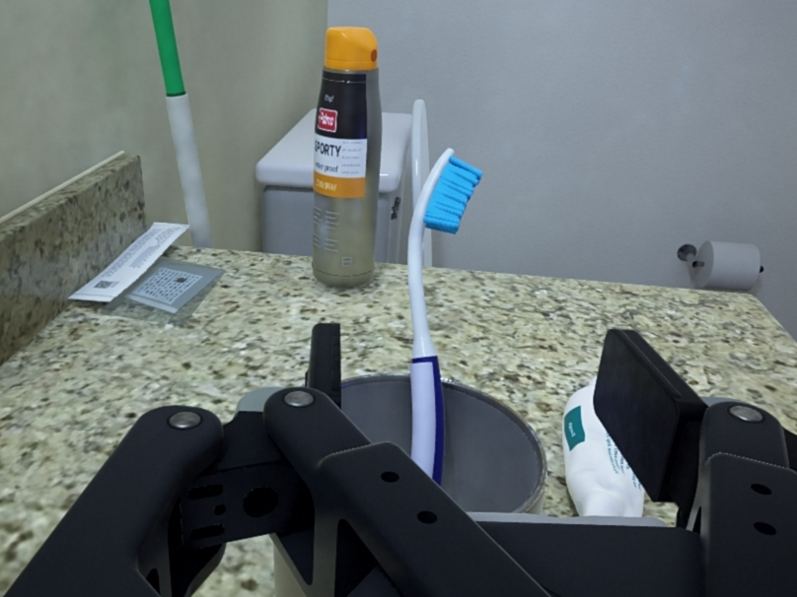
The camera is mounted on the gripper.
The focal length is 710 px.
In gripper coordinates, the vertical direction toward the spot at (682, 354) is down.
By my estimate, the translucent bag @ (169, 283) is 22.2 inches from the camera.
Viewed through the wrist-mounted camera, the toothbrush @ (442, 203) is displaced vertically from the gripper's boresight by 0.6 inches up.
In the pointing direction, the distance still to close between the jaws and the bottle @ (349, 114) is 15.0 inches.
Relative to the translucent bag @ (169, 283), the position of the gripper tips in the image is lower.
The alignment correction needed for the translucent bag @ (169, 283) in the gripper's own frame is 6.4 inches left and 4.7 inches down.
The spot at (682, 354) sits 15.3 inches from the gripper's fingertips.
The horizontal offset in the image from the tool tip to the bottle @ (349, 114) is 0.8 inches left.
